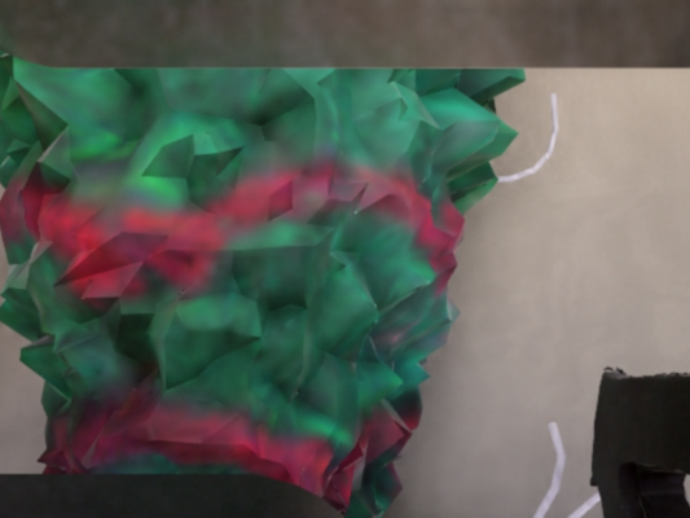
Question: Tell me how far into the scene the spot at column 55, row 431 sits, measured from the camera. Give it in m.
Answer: About 0.121 m

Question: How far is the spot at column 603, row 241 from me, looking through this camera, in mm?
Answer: About 172 mm

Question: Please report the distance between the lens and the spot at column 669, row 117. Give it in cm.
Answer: About 17.8 cm

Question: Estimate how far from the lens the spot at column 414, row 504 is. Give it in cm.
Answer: About 16.1 cm

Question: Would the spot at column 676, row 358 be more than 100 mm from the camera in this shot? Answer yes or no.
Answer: Yes

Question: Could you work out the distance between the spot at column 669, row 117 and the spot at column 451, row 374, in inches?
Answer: About 2.6 in

